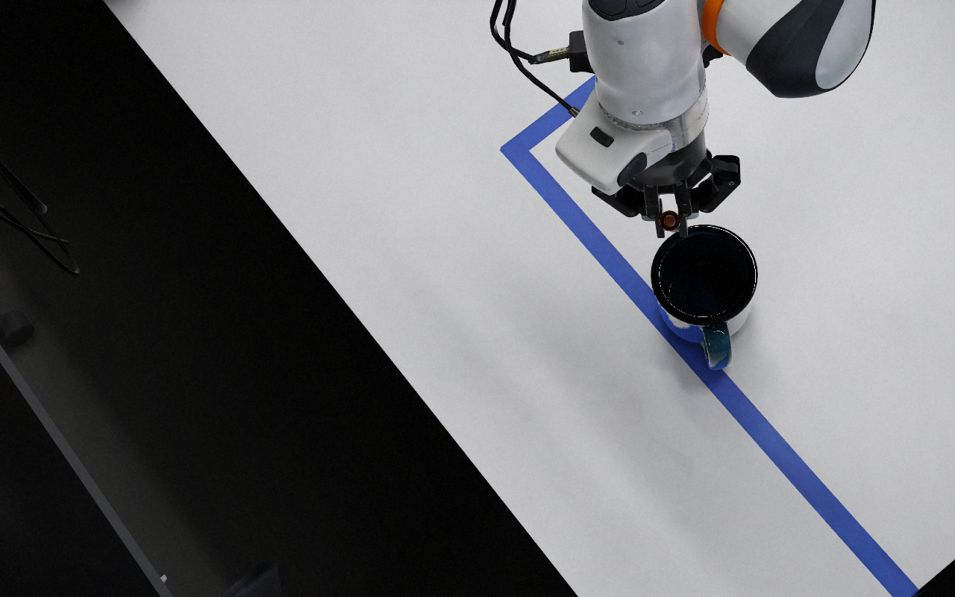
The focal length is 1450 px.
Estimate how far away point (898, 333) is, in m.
1.479
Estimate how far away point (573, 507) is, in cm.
147.9
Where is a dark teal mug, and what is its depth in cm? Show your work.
Location: (697, 292)
Edges: (683, 338), (720, 226)
Size in the image = sqrt((720 - 683)^2 + (338 - 226)^2) = 118 px
True size ≈ 12.5 cm
Depth = focal length * true size / size in the image = 1450 * 12.5 / 118 = 153.6 cm
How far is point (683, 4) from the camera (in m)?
1.061
